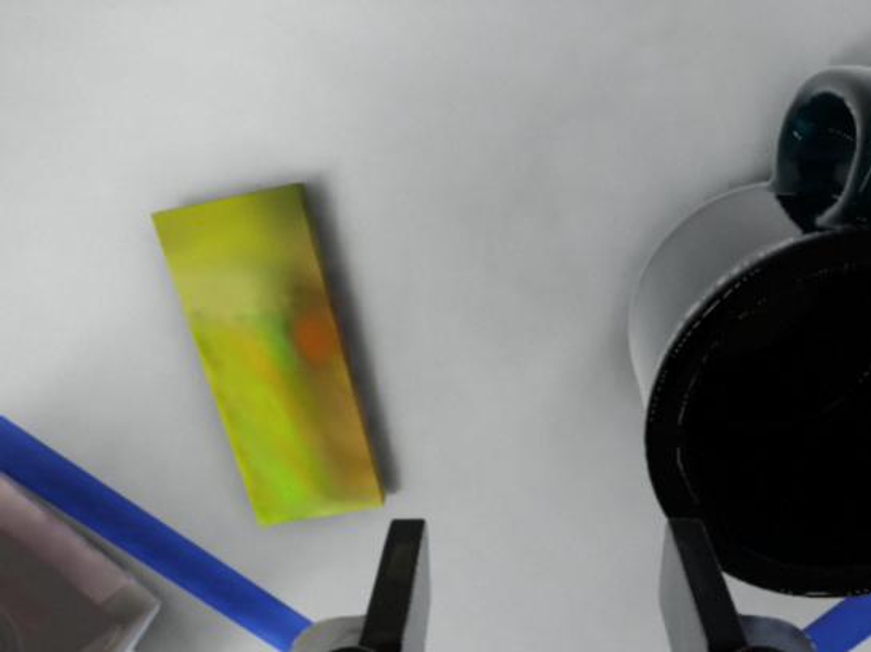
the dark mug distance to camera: 28.5 centimetres
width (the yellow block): 5.2 centimetres
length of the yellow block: 12.4 centimetres
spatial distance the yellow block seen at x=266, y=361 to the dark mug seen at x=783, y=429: 18.7 centimetres
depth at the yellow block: 28.3 centimetres
